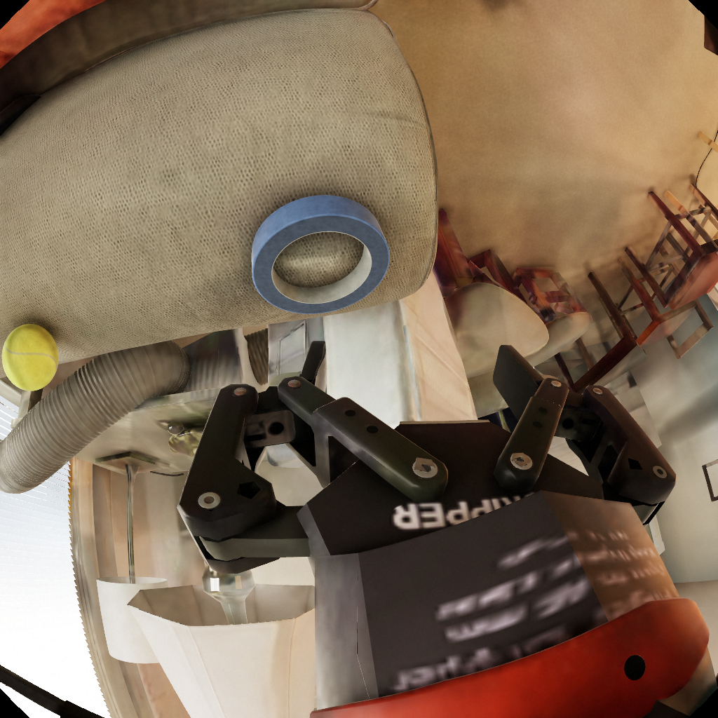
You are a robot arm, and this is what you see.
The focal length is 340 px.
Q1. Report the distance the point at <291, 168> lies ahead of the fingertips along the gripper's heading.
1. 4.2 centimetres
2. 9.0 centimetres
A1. 2

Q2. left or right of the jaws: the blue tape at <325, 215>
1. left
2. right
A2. 1

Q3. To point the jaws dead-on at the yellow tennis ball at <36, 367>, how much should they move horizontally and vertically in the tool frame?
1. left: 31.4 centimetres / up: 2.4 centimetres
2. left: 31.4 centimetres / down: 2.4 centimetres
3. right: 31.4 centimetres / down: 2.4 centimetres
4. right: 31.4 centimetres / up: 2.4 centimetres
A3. 2

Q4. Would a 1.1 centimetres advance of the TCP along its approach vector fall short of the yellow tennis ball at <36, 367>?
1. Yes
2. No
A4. 1

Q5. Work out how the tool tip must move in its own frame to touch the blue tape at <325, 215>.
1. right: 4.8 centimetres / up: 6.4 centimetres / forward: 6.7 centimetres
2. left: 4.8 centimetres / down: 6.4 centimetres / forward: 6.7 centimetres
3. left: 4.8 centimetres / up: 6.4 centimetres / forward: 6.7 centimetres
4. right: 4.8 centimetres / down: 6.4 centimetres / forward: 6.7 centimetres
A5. 3

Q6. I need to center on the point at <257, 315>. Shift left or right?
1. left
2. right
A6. 1

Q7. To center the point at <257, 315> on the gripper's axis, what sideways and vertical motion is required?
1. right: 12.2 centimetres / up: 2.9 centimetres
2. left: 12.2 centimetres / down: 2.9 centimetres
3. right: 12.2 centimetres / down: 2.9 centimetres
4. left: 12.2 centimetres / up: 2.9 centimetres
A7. 2

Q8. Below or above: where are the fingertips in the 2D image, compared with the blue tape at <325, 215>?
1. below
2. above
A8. 1

